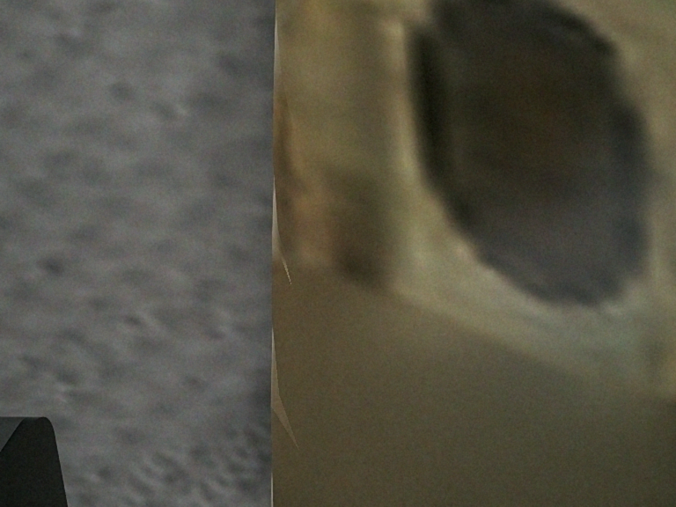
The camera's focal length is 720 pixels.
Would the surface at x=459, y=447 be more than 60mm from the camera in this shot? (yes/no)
Yes
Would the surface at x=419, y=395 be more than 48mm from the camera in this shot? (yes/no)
Yes
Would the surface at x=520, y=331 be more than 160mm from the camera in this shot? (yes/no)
No
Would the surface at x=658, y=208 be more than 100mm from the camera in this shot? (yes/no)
No
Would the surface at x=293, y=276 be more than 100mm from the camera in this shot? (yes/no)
No
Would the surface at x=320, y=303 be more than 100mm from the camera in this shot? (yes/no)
No
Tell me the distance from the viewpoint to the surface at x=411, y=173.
~80mm
